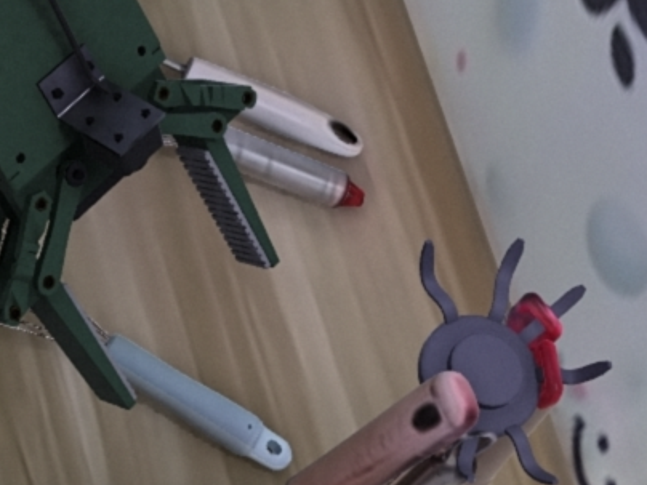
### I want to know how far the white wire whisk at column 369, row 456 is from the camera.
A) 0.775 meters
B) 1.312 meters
A

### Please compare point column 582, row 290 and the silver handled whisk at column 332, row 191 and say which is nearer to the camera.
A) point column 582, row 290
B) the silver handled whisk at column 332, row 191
A

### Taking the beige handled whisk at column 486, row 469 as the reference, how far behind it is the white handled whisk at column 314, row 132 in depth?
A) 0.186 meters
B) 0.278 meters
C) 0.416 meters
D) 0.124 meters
C

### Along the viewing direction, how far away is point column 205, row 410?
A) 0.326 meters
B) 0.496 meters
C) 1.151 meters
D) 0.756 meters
C

